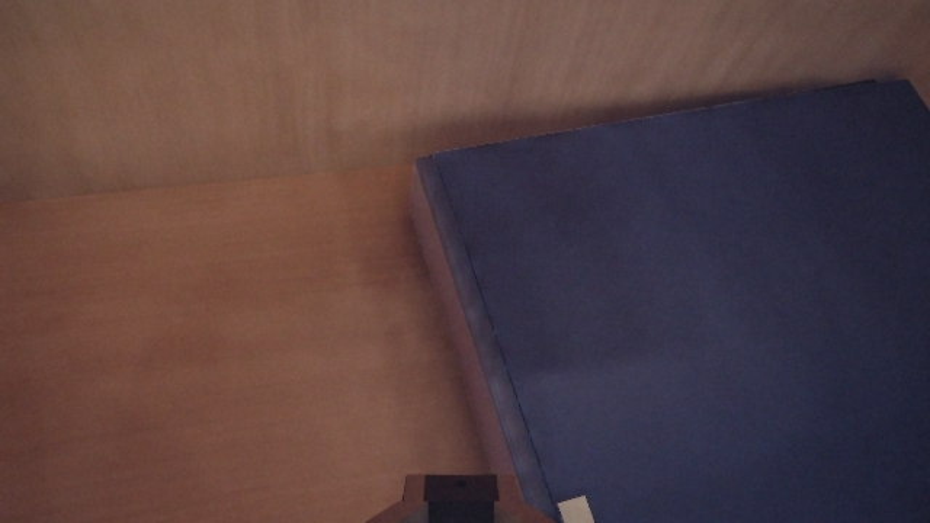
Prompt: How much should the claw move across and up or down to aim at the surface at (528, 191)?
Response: Right 25 mm / up 70 mm.

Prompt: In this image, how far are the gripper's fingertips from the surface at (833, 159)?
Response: About 225 mm.

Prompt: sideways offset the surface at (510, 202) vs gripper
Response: Right 18 mm.

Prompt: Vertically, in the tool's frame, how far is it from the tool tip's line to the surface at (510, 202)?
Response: Up 66 mm.

